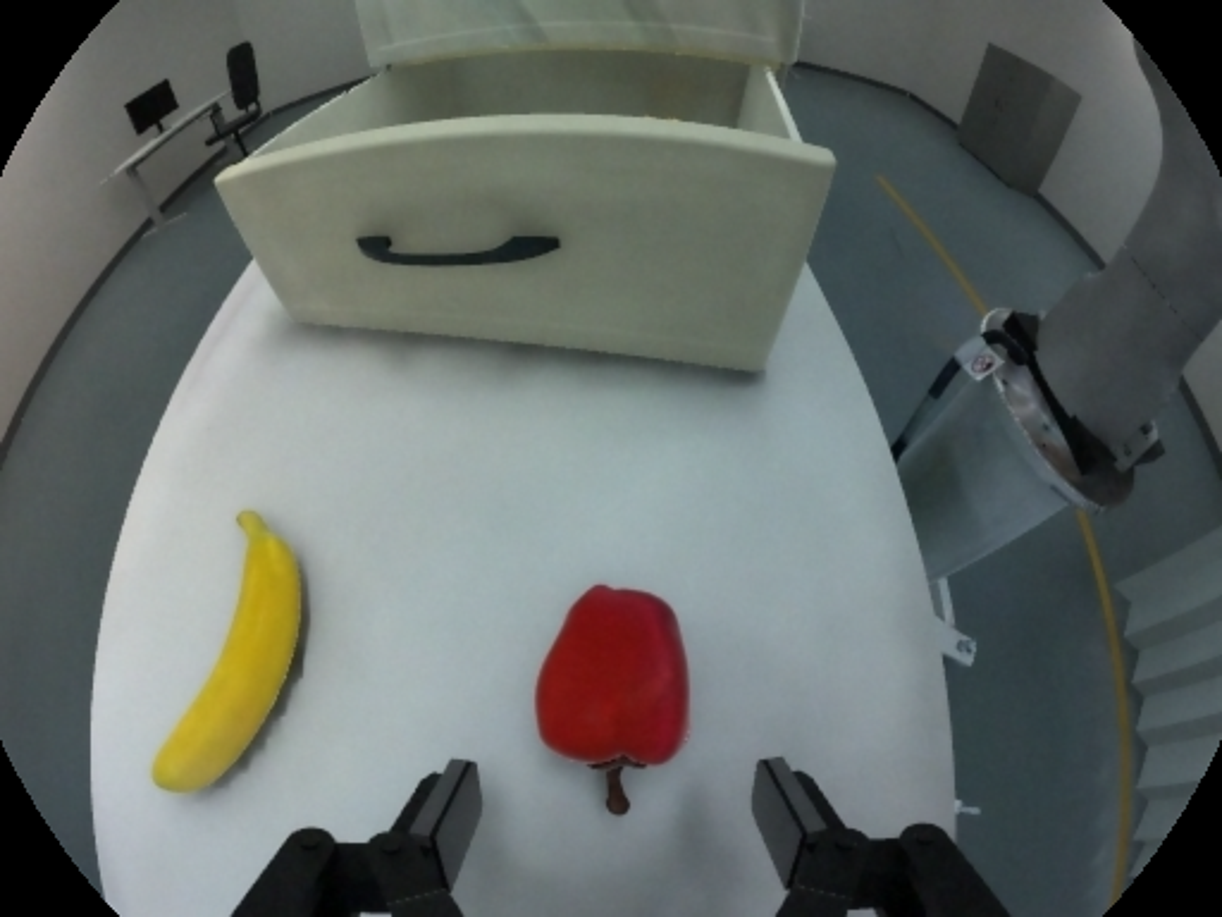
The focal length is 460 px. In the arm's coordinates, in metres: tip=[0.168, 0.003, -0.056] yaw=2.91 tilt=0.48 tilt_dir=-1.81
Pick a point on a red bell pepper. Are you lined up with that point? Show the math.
Red bell pepper: at (621, 641)
Spot straight below the gripper: (615, 765)
Offset right in the image: about 0.003 m
Offset up in the image: about 0.049 m
Image right, in the arm's axes = (cos(yaw), sin(yaw)) = (cos(2.91), sin(2.91)) = (-0.973, 0.230)
Image up, in the arm's axes = (-sin(yaw), cos(yaw)) = (-0.230, -0.973)
Move = offset right * image right + offset up * image up = 0.003 * (-0.973, 0.230) + 0.049 * (-0.230, -0.973) = (-0.014, -0.047) m
Target = tip + move = (0.168, 0.003) + (-0.014, -0.047) = (0.154, -0.044) m
Distance to move = sqrt((-0.014)^2 + (-0.047)^2) = 0.049 m
Lined up (within 0.02 m)? 0.049 >= 0.02, so no
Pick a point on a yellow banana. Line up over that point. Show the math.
Yellow banana: at (268, 614)
Spot straight below the gripper: (615, 765)
Offset right in the image: about -0.176 m
Offset up in the image: about 0.049 m
Image right, in the arm's axes = (cos(yaw), sin(yaw)) = (cos(2.91), sin(2.91)) = (-0.973, 0.230)
Image up, in the arm's axes = (-sin(yaw), cos(yaw)) = (-0.230, -0.973)
Move = offset right * image right + offset up * image up = -0.176 * (-0.973, 0.230) + 0.049 * (-0.230, -0.973) = (0.160, -0.088) m
Target = tip + move = (0.168, 0.003) + (0.160, -0.088) = (0.328, -0.085) m
Distance to move = sqrt(0.160^2 + (-0.088)^2) = 0.183 m
Lined up before the move (within 0.02 m)? 0.183 >= 0.02, so no
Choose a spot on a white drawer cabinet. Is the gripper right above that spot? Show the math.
White drawer cabinet: at (471, 168)
Spot straight below the gripper: (615, 765)
Offset right in the image: about -0.070 m
Offset up in the image: about 0.250 m
Image right, in the arm's axes = (cos(yaw), sin(yaw)) = (cos(2.91), sin(2.91)) = (-0.973, 0.230)
Image up, in the arm's axes = (-sin(yaw), cos(yaw)) = (-0.230, -0.973)
Move = offset right * image right + offset up * image up = -0.070 * (-0.973, 0.230) + 0.250 * (-0.230, -0.973) = (0.011, -0.259) m
Target = tip + move = (0.168, 0.003) + (0.011, -0.259) = (0.179, -0.256) m
Distance to move = sqrt(0.011^2 + (-0.259)^2) = 0.259 m
Lined up (within 0.02 m)? 0.259 >= 0.02, so no
